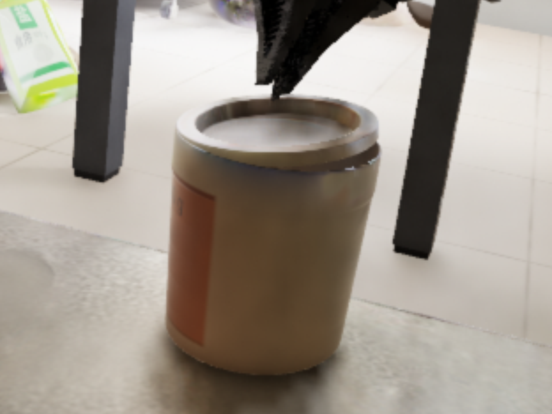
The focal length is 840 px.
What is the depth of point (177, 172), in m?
0.425
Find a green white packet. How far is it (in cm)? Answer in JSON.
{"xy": [29, 18], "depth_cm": 120.9}
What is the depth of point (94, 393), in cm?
39.8
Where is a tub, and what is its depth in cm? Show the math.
Pixel: (266, 306)
Edge pixels: (168, 249), (358, 261)
Apparent span = √((358 − 168)² + (261 − 249)²) = 190 px
Actual span ≈ 10.0 cm
Distance = focal length × actual span / apparent span = 840 × 10.0 / 190 = 44.2 cm
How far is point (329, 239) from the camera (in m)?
0.419
